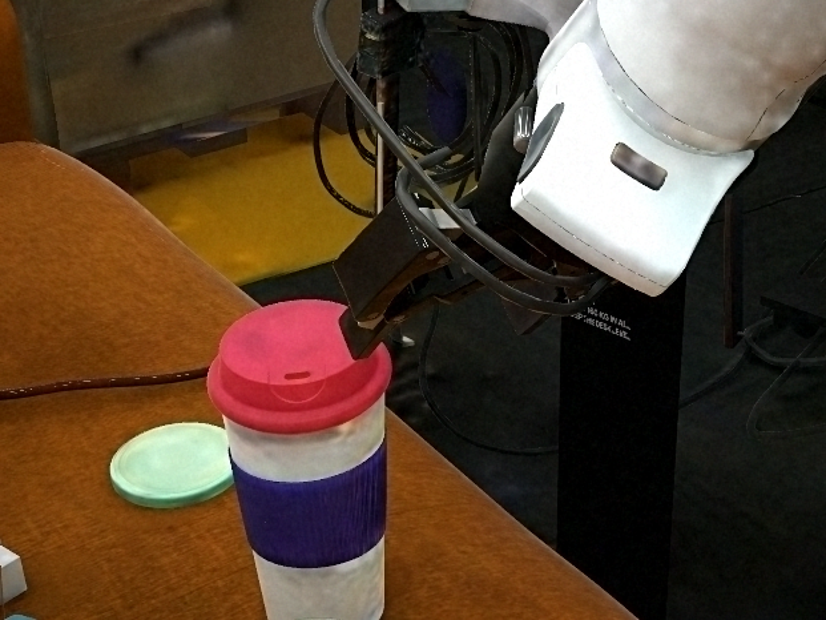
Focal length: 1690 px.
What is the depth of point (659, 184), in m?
0.600
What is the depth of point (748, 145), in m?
0.619
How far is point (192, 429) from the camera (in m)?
1.114
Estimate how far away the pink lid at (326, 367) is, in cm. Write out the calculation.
Physical size ≈ 9.6 cm
Edge pixels: (210, 367), (392, 367)
Size in the image = 392 - 210 = 182 px
Distance = focal length × physical size / size in the image = 1690 × 9.6 / 182 = 89.1 cm
